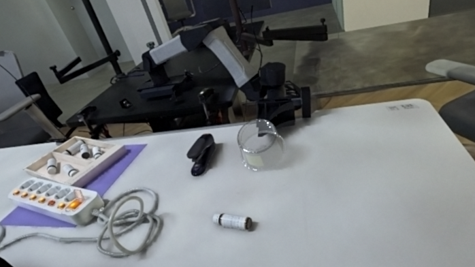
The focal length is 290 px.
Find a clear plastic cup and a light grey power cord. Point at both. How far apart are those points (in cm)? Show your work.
Clear plastic cup: pixel (256, 146), depth ≈ 65.1 cm
Light grey power cord: pixel (101, 238), depth ≈ 58.2 cm
Gap in the image plane ≈ 36.3 cm
Depth gap = 65.1 - 58.2 = 6.9 cm
Distance = sqrt(gap in the image plane^2 + depth gap^2) = sqrt(36.3^2 + 6.9^2) = 36.9 cm
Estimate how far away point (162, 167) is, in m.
0.80
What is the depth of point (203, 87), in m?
1.13
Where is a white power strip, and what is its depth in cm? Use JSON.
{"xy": [82, 206], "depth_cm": 65.6}
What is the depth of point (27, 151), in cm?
107.8
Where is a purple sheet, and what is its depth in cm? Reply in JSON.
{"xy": [111, 171], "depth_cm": 83.0}
